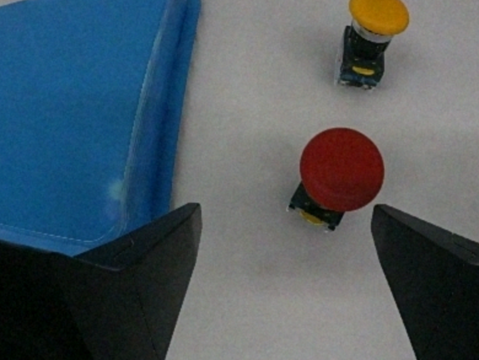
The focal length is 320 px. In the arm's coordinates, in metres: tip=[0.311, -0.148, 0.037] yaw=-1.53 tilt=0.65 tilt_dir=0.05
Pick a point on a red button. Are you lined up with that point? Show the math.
Red button: at (348, 172)
Going straight down, the gripper lands at: (277, 240)
Offset right in the picture ~ 0.028 m
Offset up in the picture ~ 0.022 m
Picture right, in the arm's axes = (cos(yaw), sin(yaw)) = (cos(-1.53), sin(-1.53)) = (0.041, -0.999)
Picture up, in the arm's axes = (-sin(yaw), cos(yaw)) = (0.999, 0.041)
Move = offset right * picture right + offset up * picture up = 0.028 * (0.041, -0.999) + 0.022 * (0.999, 0.041) = (0.023, -0.027) m
Target = tip + move = (0.311, -0.148) + (0.023, -0.027) = (0.334, -0.175) m
Length of the move = sqrt(0.023**2 + (-0.027)**2) = 0.035 m
Lined up (within 0.02 m)? 0.035 >= 0.02, so no
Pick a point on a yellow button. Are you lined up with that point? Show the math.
Yellow button: at (353, 69)
Going straight down, the gripper lands at: (277, 240)
Offset right in the picture ~ 0.050 m
Offset up in the picture ~ 0.109 m
Picture right, in the arm's axes = (cos(yaw), sin(yaw)) = (cos(-1.53), sin(-1.53)) = (0.041, -0.999)
Picture up, in the arm's axes = (-sin(yaw), cos(yaw)) = (0.999, 0.041)
Move = offset right * picture right + offset up * picture up = 0.050 * (0.041, -0.999) + 0.109 * (0.999, 0.041) = (0.111, -0.045) m
Target = tip + move = (0.311, -0.148) + (0.111, -0.045) = (0.422, -0.193) m
Length of the move = sqrt(0.111**2 + (-0.045)**2) = 0.120 m
Lined up (within 0.02 m)? 0.120 >= 0.02, so no
